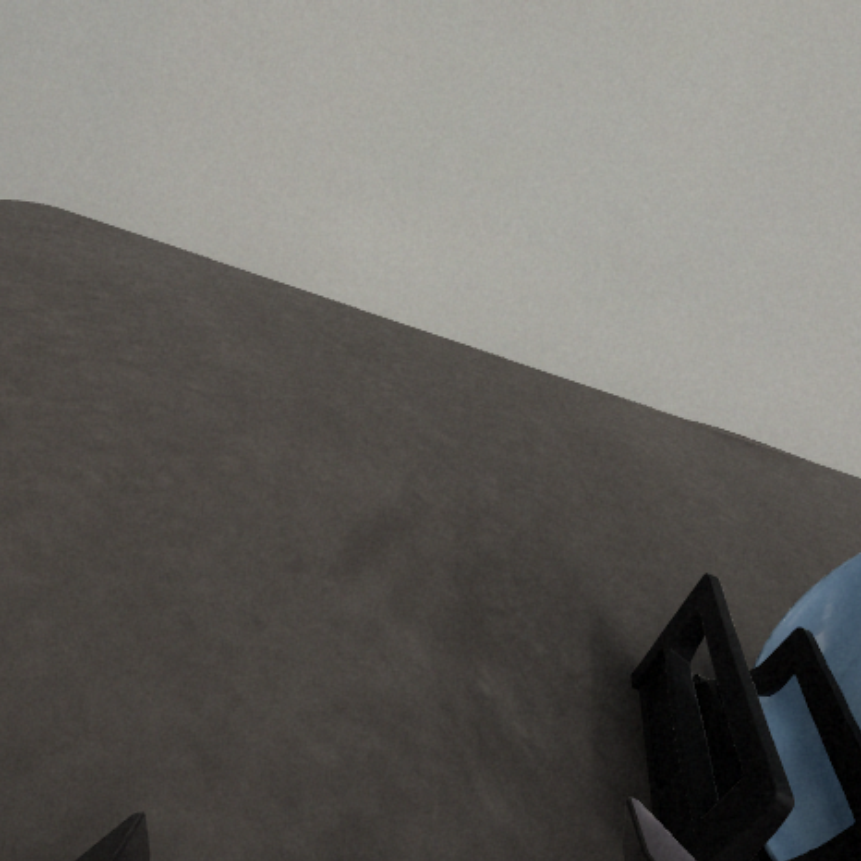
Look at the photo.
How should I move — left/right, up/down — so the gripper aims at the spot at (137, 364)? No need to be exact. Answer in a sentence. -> To center the spot at (137, 364) on the tool axis, the gripper moves 21 cm to the left and 6 cm up.
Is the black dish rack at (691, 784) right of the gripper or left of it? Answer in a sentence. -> The black dish rack is positioned to the gripper's right.
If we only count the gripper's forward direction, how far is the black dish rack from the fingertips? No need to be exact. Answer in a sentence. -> The fingertips would draw even with the black dish rack after a forward move of 11 cm.
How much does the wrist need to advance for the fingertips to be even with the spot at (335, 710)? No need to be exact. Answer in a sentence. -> To be level with the spot at (335, 710), the gripper must still advance 13 cm.
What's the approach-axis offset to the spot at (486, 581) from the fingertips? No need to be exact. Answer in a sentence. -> Depth-wise, along the approach, the spot at (486, 581) lies in front of the fingers by 24 cm.
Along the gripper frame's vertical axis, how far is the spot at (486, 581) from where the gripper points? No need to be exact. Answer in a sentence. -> For the arm to point straight at the spot at (486, 581), its up/down shift in the gripper frame is 6 cm down.
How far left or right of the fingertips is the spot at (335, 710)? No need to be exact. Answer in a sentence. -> I need to move sideways to line up with the spot at (335, 710), and the move is 3 cm to the left.
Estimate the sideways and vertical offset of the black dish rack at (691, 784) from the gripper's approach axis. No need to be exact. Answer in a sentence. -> The sideways and vertical offset from the gripper's axis to the black dish rack at (691, 784) is 11 cm to the right and 8 cm down.
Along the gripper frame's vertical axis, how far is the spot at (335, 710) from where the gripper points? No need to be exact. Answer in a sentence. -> The gripper's vertical error to the spot at (335, 710), expressed in its own frame, is 7 cm down.
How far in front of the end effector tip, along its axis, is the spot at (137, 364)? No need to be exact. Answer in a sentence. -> The fingertips would draw even with the spot at (137, 364) after a forward move of 34 cm.
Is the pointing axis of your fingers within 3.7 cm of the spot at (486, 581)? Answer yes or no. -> No.
